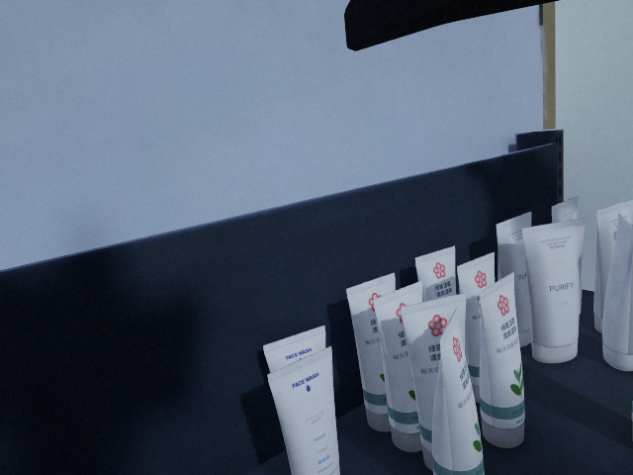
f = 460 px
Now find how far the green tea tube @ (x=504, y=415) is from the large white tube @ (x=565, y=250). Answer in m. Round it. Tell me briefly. Straight line: 0.22 m.
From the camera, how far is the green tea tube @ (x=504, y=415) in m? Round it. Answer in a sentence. It's roughly 0.41 m from the lens.
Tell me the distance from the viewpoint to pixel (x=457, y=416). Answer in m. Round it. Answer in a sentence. I'd estimate 0.33 m.
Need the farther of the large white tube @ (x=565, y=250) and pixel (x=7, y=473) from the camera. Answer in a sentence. That's the large white tube @ (x=565, y=250).
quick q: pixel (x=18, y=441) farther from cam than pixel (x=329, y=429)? no
